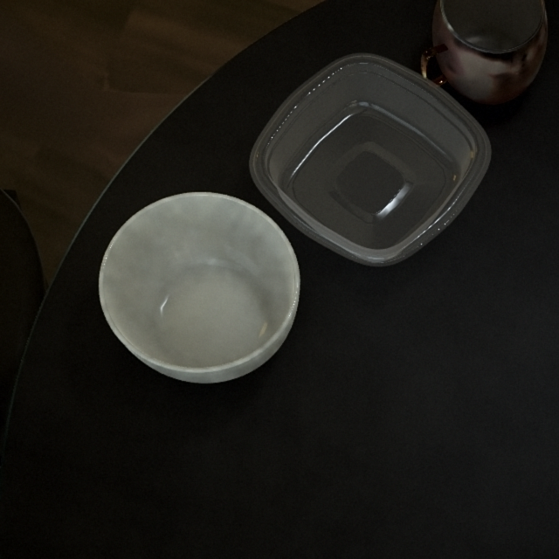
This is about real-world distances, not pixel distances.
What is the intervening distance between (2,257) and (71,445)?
1.443ft

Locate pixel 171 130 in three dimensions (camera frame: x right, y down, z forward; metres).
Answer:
(-0.094, -0.129, 1.804)

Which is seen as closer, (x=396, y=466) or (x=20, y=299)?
(x=396, y=466)

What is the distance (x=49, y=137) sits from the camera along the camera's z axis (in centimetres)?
264.4

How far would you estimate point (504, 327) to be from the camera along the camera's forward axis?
1.72 m

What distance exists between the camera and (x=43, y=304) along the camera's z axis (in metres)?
1.74

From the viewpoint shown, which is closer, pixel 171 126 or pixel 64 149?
pixel 171 126

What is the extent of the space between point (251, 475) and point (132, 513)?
100mm

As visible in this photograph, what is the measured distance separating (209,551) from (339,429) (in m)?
0.15

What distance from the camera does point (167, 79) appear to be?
2.68 meters

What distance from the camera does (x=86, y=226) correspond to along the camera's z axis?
1.77 meters

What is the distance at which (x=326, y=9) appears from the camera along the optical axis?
1.85 metres

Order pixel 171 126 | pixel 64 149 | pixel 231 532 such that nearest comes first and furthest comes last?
pixel 231 532 < pixel 171 126 < pixel 64 149

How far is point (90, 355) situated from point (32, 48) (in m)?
1.06

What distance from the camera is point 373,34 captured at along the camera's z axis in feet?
6.04

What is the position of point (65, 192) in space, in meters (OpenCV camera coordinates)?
(-0.269, -0.109, 2.611)

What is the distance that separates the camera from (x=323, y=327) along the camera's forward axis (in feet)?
5.66
